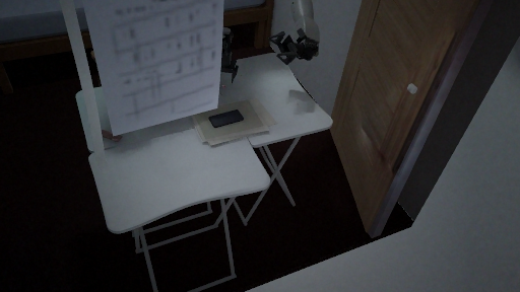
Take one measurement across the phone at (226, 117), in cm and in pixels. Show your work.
Physical size ~ 13.6 cm
Edges: (211, 122), (241, 114)
Size in the image = sqrt((241 - 211)**2 + (122 - 114)**2) = 31 px
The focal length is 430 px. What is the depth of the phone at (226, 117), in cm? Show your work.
Distance = focal length * physical size / size in the image = 430 * 13.6 / 31 = 188.6 cm
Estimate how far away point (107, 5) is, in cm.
87.1
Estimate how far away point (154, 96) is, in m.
1.08
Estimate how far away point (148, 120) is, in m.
1.13
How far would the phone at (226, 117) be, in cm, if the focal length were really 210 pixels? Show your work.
Distance = focal length * physical size / size in the image = 210 * 13.6 / 31 = 92.1 cm
